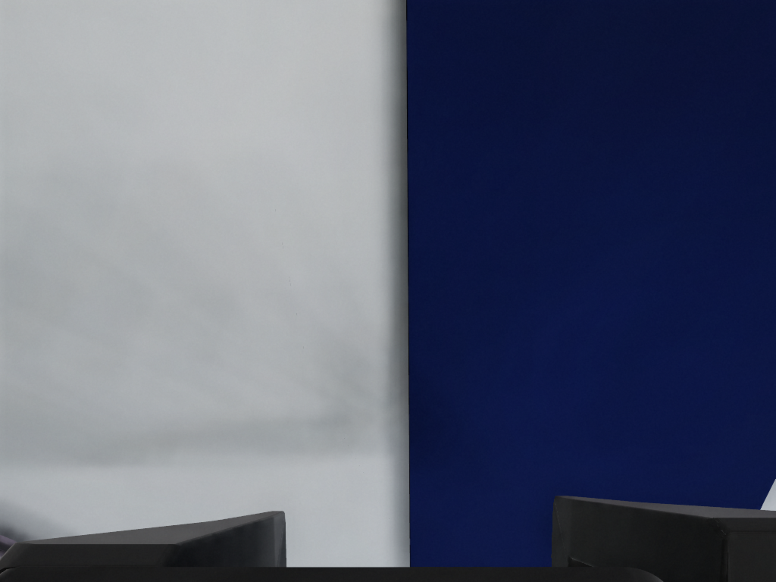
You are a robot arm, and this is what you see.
Q: Estimate the straight-line distance from the gripper tips to the surface at (473, 428).
[A] 15 millimeters
[B] 8 millimeters
[C] 26 millimeters
[D] 46 millimeters
A: C
Q: how far away is the surface at (511, 409) from the camera in this shot
[A] 119 millimeters
[B] 277 millimeters
[C] 422 millimeters
[D] 182 millimeters
A: D
Q: From the tips of the fingers, how far is it to the surface at (167, 433)?
[A] 58 millimeters
[B] 118 millimeters
A: A
Q: Which direction and how far sideways to align the fingertips with the surface at (511, 409)?
A: right by 19 millimeters
